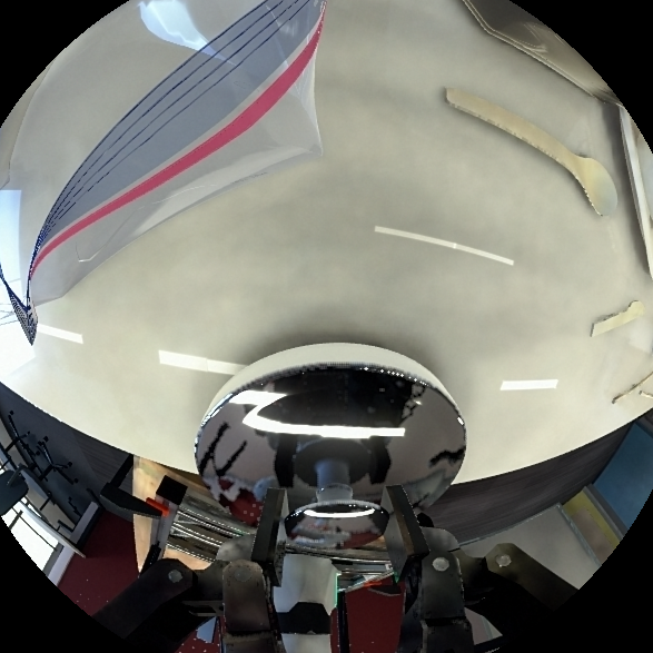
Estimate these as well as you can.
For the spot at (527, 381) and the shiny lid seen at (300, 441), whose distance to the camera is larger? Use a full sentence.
Looking at the spot at (527, 381) and the shiny lid seen at (300, 441), the one further back is the spot at (527, 381).

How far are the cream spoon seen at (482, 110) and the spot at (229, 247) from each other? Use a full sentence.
The estimated distance from the spot at (229, 247) to the cream spoon seen at (482, 110) is 13.2 centimeters.

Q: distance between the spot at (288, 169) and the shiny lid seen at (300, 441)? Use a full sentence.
distance from the spot at (288, 169) to the shiny lid seen at (300, 441) is roughly 10.3 centimeters

